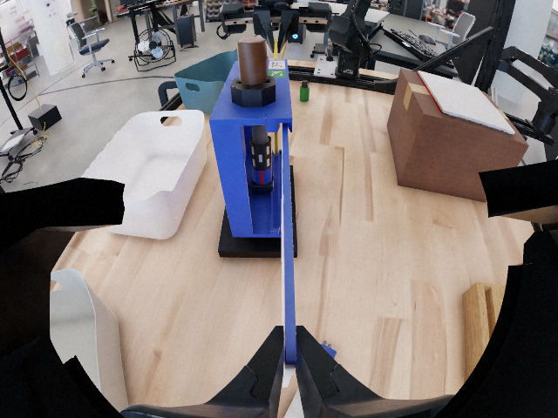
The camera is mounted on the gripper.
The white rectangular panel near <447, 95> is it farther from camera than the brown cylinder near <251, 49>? yes
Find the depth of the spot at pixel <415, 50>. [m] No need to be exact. Approximately 0.77 m.
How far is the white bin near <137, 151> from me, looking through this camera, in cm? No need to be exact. About 40 cm from the camera.
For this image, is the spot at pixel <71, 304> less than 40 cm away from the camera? yes
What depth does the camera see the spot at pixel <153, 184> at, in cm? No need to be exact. Around 39 cm.
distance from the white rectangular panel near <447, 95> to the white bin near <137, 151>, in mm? Around 493 mm, point to point.
